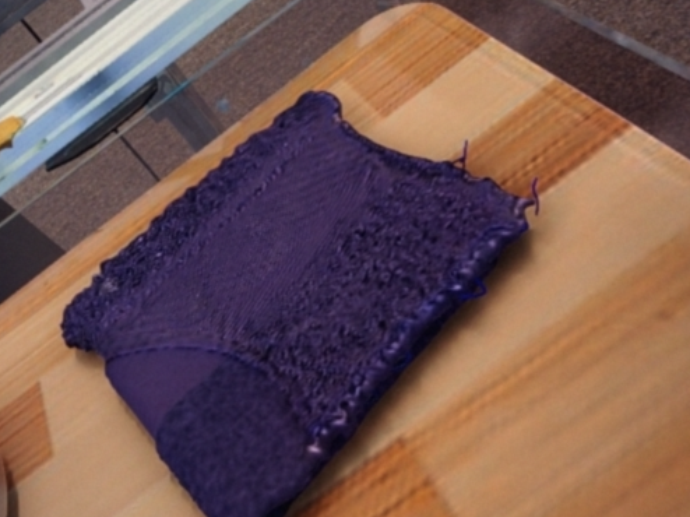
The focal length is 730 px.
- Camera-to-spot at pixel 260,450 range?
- 156 millimeters
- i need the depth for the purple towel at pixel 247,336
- 180 millimeters
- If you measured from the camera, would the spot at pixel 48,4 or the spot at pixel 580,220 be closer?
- the spot at pixel 580,220
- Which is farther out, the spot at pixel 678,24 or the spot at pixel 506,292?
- the spot at pixel 678,24
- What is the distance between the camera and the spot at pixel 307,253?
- 188 millimeters
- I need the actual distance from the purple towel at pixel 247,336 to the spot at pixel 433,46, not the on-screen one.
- 111 millimeters
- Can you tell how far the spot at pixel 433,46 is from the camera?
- 228 millimeters
